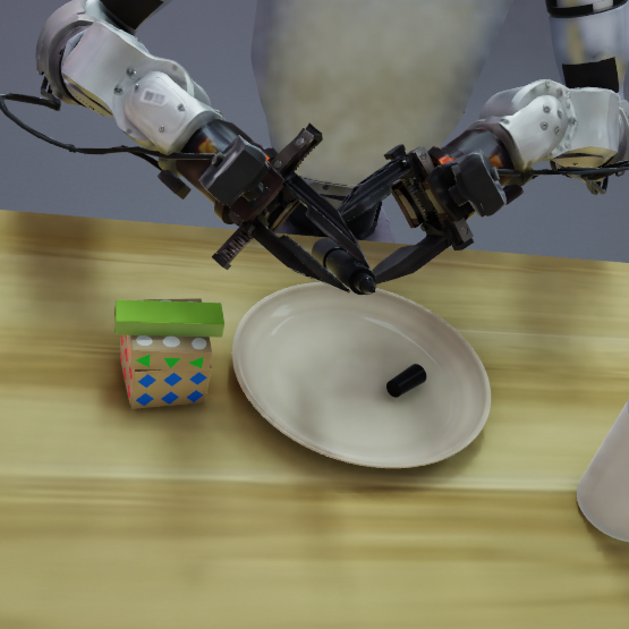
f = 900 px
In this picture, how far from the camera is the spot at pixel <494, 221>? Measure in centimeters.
244.6 centimetres

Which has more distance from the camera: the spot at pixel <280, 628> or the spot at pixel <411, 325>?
the spot at pixel <411, 325>

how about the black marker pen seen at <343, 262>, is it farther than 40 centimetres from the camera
yes

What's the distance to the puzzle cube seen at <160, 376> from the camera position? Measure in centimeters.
60.6 centimetres

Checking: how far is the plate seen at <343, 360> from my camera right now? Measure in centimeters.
69.6 centimetres

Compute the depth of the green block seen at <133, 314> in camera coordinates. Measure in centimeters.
59.3 centimetres

